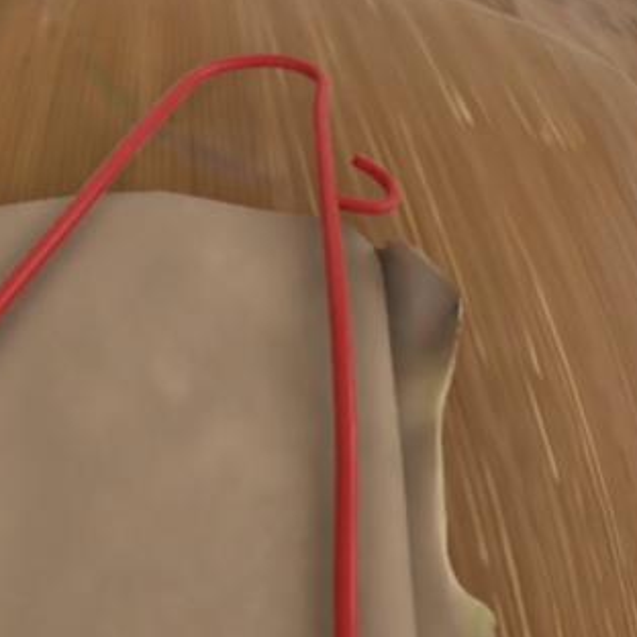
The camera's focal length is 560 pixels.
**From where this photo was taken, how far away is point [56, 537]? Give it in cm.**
11.7 cm

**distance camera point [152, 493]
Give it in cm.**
12.9 cm

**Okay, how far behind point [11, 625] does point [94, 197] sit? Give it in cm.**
6.0 cm

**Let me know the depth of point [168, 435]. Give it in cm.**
13.8 cm

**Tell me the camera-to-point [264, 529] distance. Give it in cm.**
13.3 cm

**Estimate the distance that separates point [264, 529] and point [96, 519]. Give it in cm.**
4.2 cm

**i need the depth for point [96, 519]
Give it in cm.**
12.2 cm

